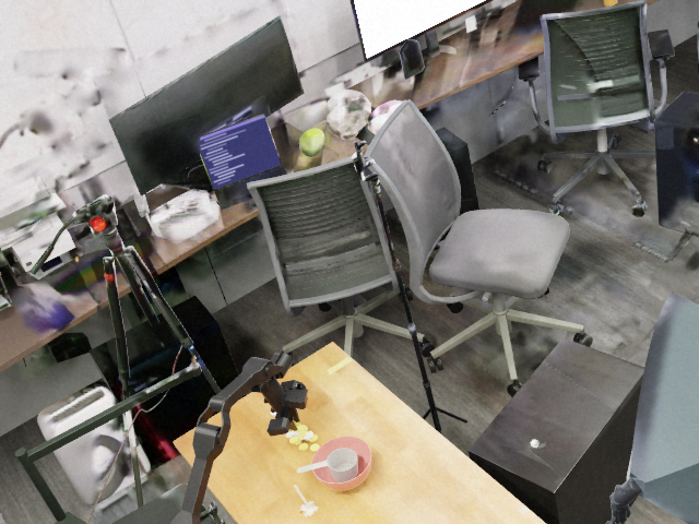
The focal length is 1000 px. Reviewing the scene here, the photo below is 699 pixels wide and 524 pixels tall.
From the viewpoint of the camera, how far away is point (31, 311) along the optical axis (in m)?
3.803

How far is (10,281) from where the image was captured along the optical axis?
4.014m

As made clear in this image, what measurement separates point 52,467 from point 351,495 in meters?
1.940

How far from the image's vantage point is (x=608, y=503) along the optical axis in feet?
10.656

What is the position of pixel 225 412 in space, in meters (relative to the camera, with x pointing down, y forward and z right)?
(0.393, 2.628, -0.325)

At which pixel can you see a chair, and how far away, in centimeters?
(345,229), 379.9 centimeters

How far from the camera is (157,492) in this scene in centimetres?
396.2

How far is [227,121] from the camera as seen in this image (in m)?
4.142

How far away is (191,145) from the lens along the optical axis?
4056 millimetres

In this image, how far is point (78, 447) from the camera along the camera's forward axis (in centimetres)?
379.7

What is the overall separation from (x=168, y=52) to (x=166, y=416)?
1.486 m

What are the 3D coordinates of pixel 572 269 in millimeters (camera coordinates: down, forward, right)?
(32, 4464, 993)

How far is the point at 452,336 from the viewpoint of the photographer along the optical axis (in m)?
4.291

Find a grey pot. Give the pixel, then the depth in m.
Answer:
[345,464], 2.829 m

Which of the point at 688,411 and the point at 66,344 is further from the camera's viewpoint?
the point at 66,344

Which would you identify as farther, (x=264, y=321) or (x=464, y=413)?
(x=264, y=321)

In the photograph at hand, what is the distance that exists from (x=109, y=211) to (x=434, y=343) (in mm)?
1553

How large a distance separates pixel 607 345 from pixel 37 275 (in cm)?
229.9

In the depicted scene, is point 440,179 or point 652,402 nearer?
point 652,402
